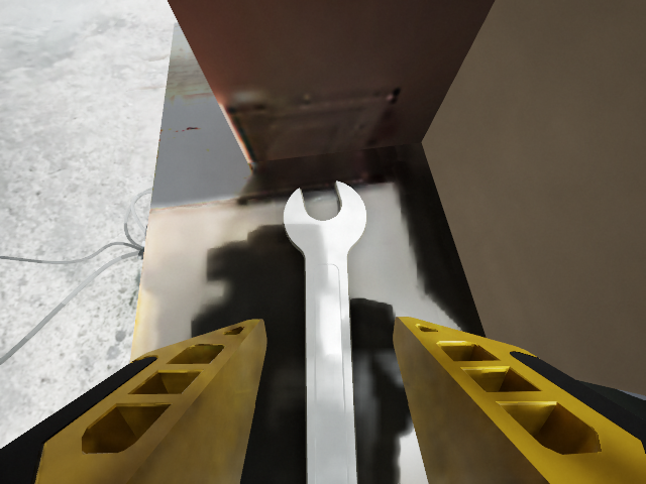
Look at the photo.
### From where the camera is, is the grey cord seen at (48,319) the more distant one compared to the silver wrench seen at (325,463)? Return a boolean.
True

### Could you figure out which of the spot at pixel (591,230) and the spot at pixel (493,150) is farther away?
The spot at pixel (493,150)

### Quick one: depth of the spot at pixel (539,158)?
~3.4 inches

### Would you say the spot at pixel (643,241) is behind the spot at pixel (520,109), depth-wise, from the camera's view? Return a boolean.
False

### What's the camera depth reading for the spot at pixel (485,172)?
~4.4 inches

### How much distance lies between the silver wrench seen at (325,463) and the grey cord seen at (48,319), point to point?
~30.9 inches

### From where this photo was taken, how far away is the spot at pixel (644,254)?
~2.4 inches

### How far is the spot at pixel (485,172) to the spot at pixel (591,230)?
~2.0 inches

